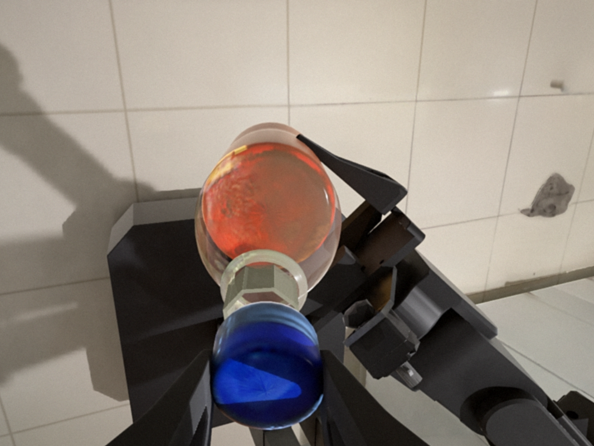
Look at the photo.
The in-plane displacement between the gripper axis and the orange soda bottle at (x=293, y=238) amounts to 1.1 cm to the right and 1.9 cm up.
Counting only the direction the gripper points, the orange soda bottle at (x=293, y=238) is ahead of the jaw tips by 4.9 cm.
